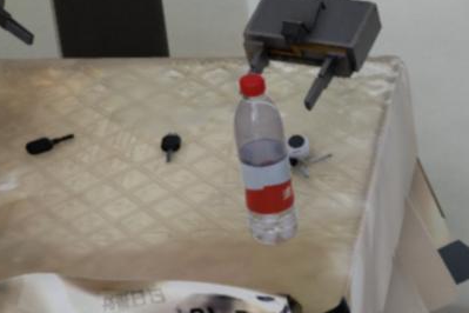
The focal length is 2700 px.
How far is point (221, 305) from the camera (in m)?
3.083
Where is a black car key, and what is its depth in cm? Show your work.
Location: (32, 147)
Edge pixels: (27, 150), (73, 135)
Size in pixels = √((73 - 27)² + (150 - 135)²) = 48 px
Physical size ≈ 6.9 cm
Distance = focal length × physical size / size in pixels = 2700 × 6.9 / 48 = 388.1 cm
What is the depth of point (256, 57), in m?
3.367
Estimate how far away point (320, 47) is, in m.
3.349
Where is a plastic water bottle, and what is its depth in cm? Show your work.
Location: (262, 173)
Edge pixels: (241, 171), (290, 163)
Size in pixels = √((290 - 241)² + (171 - 163)²) = 50 px
Physical size ≈ 6.1 cm
Distance = focal length × physical size / size in pixels = 2700 × 6.1 / 50 = 329.4 cm
